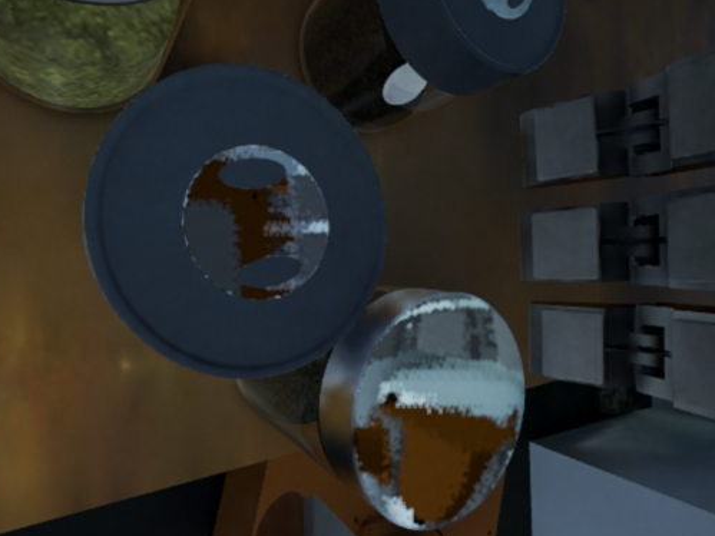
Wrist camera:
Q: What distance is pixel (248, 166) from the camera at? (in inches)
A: Around 4.7 in.
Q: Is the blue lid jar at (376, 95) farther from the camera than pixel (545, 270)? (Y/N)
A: Y
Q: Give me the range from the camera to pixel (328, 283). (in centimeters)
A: Close to 13.4 cm.
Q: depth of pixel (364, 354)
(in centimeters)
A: Roughly 13.4 cm.
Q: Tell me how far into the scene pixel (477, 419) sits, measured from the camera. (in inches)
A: Roughly 6.2 in from the viewpoint.
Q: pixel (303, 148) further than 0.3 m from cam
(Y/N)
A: N
